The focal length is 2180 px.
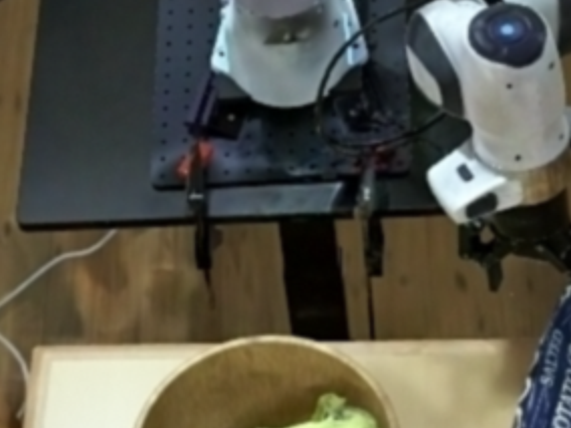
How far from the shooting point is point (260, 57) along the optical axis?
2523mm

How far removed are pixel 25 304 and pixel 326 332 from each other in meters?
0.765

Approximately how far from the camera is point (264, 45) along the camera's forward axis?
2.503 metres

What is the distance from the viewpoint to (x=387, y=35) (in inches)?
104.50

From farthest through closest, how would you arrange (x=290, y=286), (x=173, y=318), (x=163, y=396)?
(x=173, y=318) > (x=290, y=286) > (x=163, y=396)

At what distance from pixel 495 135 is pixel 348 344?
0.569 metres

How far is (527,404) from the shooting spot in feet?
7.010

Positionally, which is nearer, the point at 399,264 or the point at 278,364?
the point at 278,364

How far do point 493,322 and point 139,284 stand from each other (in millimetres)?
564

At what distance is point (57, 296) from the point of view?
346.1 cm

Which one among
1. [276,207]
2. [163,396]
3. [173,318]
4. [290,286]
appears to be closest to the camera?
[163,396]

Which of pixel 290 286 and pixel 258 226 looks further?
pixel 258 226

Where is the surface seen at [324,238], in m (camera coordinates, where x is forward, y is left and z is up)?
(2.674, -0.048, -0.030)

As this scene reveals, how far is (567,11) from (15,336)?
1645mm

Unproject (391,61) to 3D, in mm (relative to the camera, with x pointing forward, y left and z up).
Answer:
(2630, -127, 184)

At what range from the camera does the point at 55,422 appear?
2411mm

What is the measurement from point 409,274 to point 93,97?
36.13 inches

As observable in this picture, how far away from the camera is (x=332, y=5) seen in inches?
99.27

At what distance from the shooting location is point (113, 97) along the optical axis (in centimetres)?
264.8

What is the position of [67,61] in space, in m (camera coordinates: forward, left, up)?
(2.688, 0.268, 0.188)

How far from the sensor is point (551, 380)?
2.152 m

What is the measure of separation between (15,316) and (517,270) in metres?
0.794

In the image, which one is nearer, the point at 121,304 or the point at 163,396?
the point at 163,396
